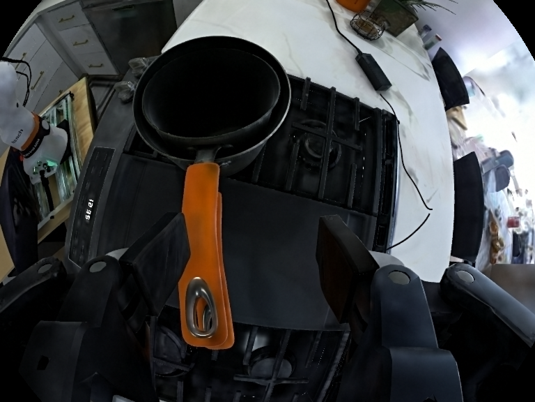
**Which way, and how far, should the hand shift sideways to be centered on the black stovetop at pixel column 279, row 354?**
I'd say 2.8 centimeters to the right.

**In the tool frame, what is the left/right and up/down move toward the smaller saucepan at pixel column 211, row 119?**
Approximately 8.9 centimeters to the left and 6.6 centimeters up.

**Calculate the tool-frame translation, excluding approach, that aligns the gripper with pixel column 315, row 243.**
In the end effector's frame, pointing the fingers straight at pixel column 315, row 243 calls for a shift of 8.8 centimeters to the right and 13.7 centimeters down.

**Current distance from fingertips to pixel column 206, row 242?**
Around 5.1 centimeters, I'd say.

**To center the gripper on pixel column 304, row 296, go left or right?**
Looks like right.

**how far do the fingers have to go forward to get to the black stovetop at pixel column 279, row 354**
Approx. 12.0 centimeters.

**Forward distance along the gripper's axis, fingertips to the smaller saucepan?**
Close to 27.8 centimeters.

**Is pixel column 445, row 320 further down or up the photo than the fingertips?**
Pixel column 445, row 320 is further down in the photo.

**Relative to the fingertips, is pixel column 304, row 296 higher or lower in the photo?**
In the photo, pixel column 304, row 296 appears lower than the fingertips.

